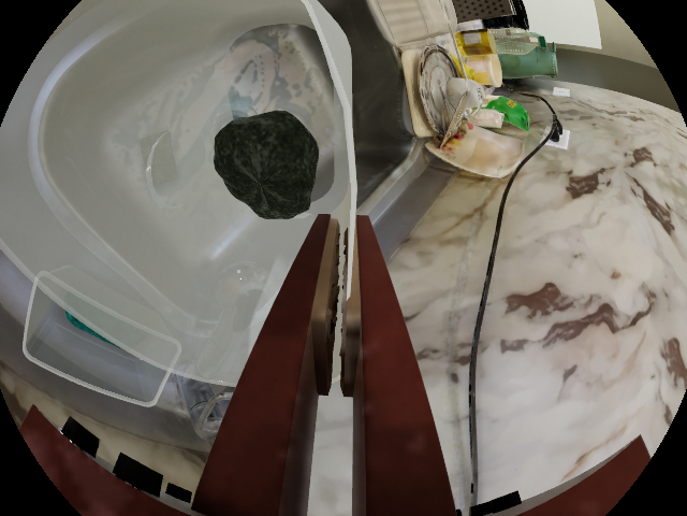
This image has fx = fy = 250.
Which one's further back, the point at x=283, y=476 or the white floral dish at x=478, y=149? Reply in plain English.
The white floral dish at x=478, y=149 is the more distant one.
Which one's further back, the yellow container at x=464, y=40 or the point at x=473, y=387? Reply in plain English.
The yellow container at x=464, y=40 is the more distant one.
Which one's further back, the point at x=348, y=20 or the black power cord at x=556, y=137? Reply in plain English.
The black power cord at x=556, y=137 is the more distant one.
